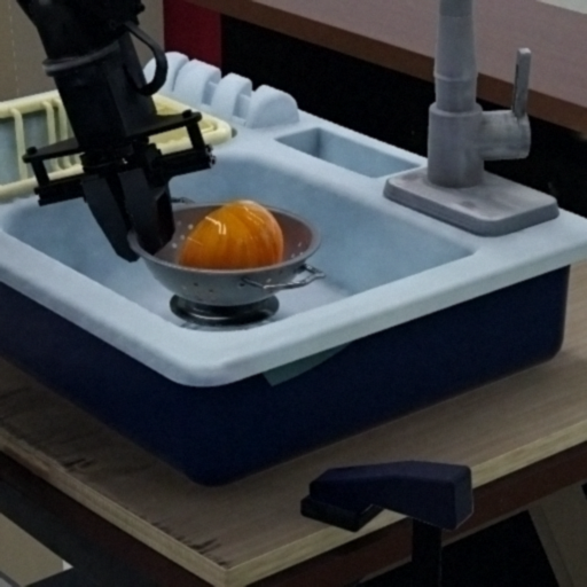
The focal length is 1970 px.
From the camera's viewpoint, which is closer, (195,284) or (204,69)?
(195,284)

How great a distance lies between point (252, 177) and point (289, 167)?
30mm

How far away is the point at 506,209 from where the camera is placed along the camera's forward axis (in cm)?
102.0

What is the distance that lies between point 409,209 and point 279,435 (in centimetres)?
17.0

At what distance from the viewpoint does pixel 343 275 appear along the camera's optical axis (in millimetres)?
1092

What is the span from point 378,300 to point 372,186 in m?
0.156

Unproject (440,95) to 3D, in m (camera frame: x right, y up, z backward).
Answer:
(0.078, 0.104, -1.038)

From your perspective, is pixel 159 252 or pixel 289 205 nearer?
pixel 159 252

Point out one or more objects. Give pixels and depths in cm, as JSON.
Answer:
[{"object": "yellow dish rack", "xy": [17, 192], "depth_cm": 105.9}]

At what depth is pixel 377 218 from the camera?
1.057 meters

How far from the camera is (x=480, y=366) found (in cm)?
101.2

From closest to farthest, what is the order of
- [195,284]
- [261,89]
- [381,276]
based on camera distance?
[195,284]
[381,276]
[261,89]

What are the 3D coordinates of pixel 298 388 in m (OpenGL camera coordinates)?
(0.002, -0.045, -0.932)

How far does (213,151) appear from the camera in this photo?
3.702 ft

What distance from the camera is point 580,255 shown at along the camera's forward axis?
3.284 feet

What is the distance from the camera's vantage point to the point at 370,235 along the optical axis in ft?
3.495

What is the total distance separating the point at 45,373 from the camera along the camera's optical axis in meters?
1.012

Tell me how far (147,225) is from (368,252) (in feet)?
0.428
